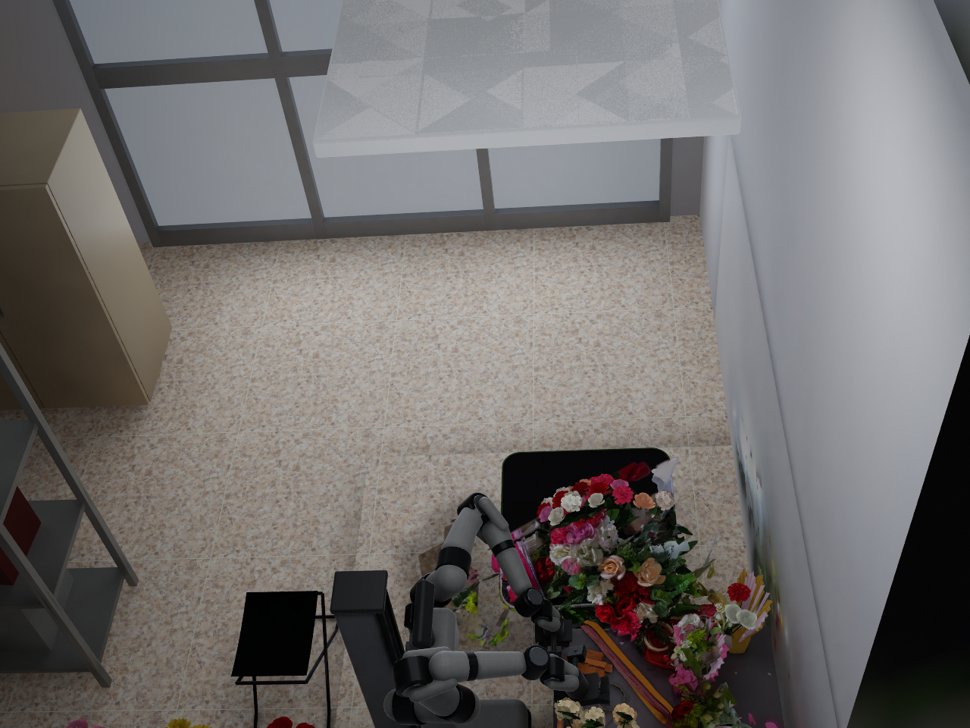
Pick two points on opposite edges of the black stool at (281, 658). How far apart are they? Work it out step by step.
True size ≈ 31.3 cm
Edges: (235, 655), (328, 662)
Apparent size = √((328 - 235)² + (662 - 655)²) = 93 px
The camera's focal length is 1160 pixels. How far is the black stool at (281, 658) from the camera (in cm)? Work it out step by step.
Depth = focal length × true size / apparent size = 1160 × 31.3 / 93 = 390.4 cm
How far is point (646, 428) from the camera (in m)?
4.538
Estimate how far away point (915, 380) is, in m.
1.914
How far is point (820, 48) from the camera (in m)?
2.557
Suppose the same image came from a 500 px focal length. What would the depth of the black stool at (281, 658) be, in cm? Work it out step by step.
Depth = focal length × true size / apparent size = 500 × 31.3 / 93 = 168.3 cm
